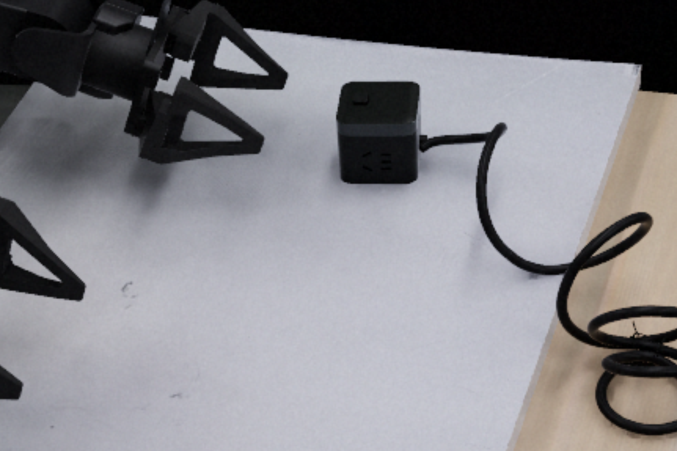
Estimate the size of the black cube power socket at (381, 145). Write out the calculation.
Actual size ≈ 7.9 cm
Edges: (381, 81), (381, 183)
Size in the image = 183 - 81 = 102 px
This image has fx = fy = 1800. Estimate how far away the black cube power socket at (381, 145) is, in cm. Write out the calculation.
Depth = focal length * actual size / size in the image = 1800 * 7.9 / 102 = 139.4 cm
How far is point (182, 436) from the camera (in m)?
1.196
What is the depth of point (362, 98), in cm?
137.5
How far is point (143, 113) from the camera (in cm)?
137.5
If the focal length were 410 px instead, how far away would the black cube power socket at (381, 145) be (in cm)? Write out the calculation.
Depth = focal length * actual size / size in the image = 410 * 7.9 / 102 = 31.8 cm
